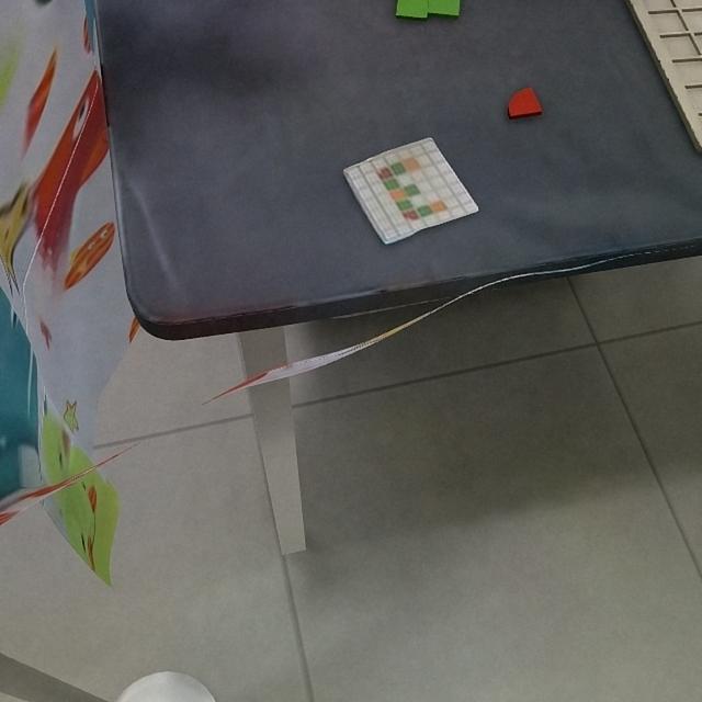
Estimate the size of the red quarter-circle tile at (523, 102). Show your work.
True span ≈ 2.3 cm
Edge pixels: (508, 105), (537, 101)
Span in the image = √((537 - 508)² + (105 - 101)²) = 29 px
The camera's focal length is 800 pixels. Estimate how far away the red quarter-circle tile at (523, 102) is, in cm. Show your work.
Distance from the camera = focal length × true span / span in the image = 800 × 2.3 / 29 = 63.4 cm
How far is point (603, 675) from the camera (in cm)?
112.1
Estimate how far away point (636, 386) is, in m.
1.34
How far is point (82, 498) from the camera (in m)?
0.66
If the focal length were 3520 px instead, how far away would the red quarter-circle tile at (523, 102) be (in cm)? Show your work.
Distance from the camera = focal length × true span / span in the image = 3520 × 2.3 / 29 = 279.2 cm
